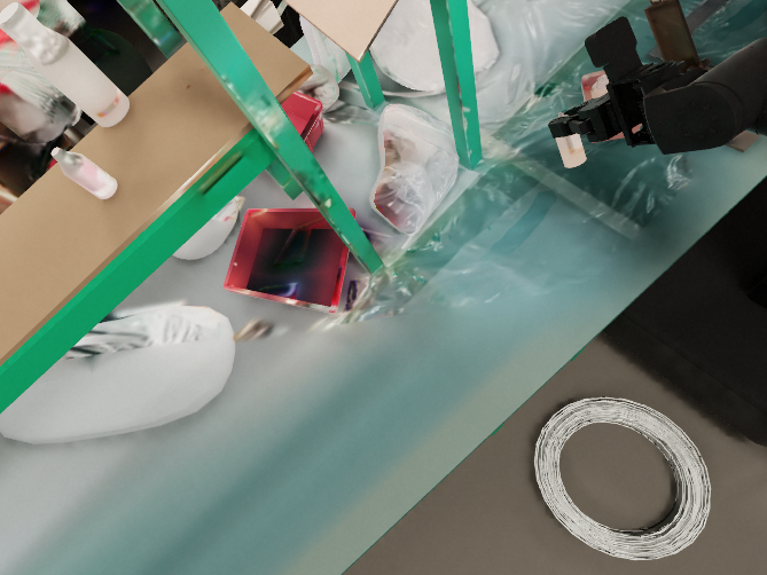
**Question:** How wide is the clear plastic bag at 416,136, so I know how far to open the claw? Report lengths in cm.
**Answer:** 17.4 centimeters.

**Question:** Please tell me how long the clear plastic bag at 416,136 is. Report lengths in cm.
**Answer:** 30.3 centimeters.

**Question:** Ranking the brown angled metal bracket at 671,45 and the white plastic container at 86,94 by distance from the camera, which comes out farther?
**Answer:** The brown angled metal bracket.

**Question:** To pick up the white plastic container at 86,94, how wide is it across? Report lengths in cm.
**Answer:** 6.5 centimeters.

